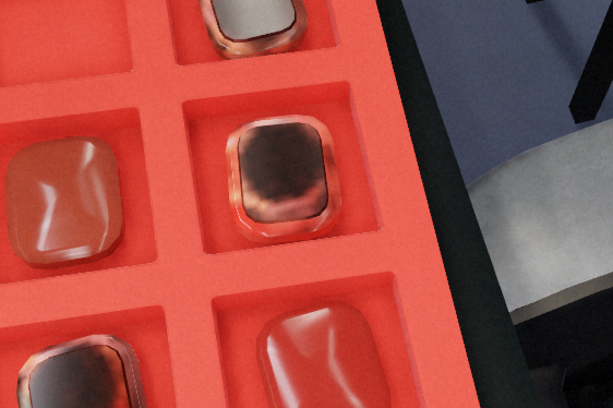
Planning a pinch grasp on the orange-brown rounded square near (41, 192): how wide is it in inches?
1.3 inches.
